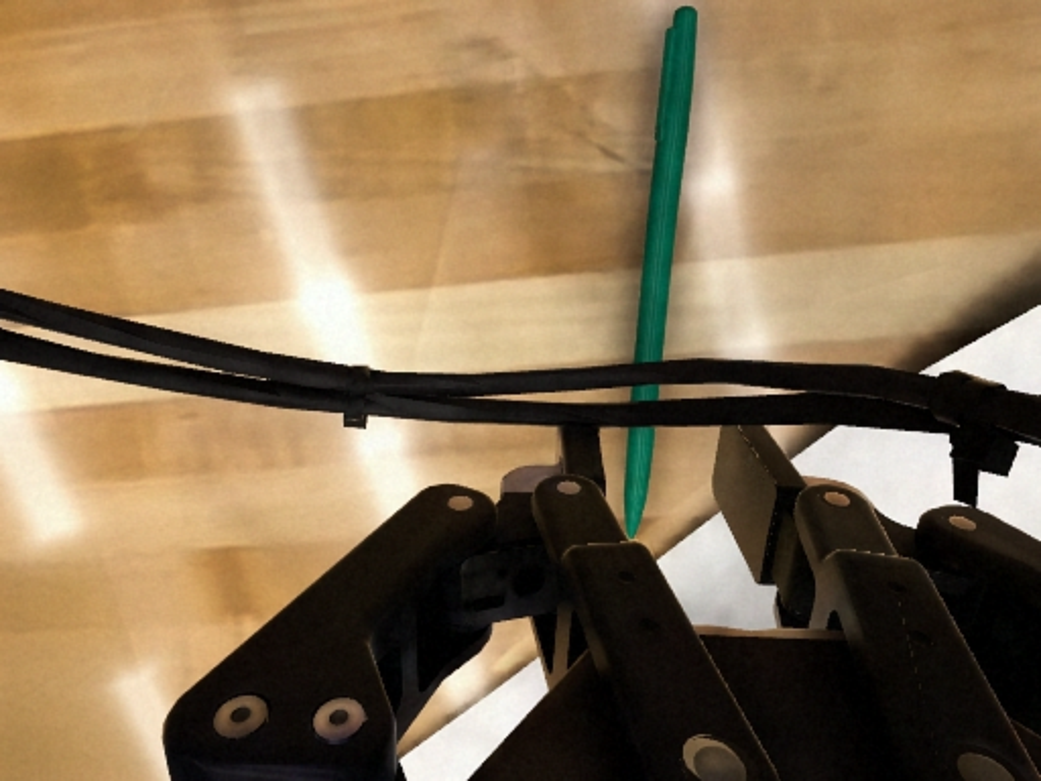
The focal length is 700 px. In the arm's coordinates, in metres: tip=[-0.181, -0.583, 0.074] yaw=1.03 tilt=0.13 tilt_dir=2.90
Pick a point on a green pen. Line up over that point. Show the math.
Green pen: pixel (653, 253)
Going straight down, the gripper lands at: (629, 386)
Error right in the image ≈ 0.003 m
Error up in the image ≈ 0.040 m
Image right, in the arm's axes = (cos(yaw), sin(yaw)) = (cos(1.03), sin(1.03)) = (0.515, 0.857)
Image up, in the arm's axes = (-sin(yaw), cos(yaw)) = (-0.857, 0.515)
Move = error right × image right + error up × image up = 0.003 × (0.515, 0.857) + 0.040 × (-0.857, 0.515) = (-0.033, 0.023) m
New position = tip + move = (-0.181, -0.583) + (-0.033, 0.023) = (-0.214, -0.560) m
Distance to move = √((-0.033)² + 0.023²) = 0.040 m
Lined up already (within 0.02 m)? 0.040 ≥ 0.02, so no
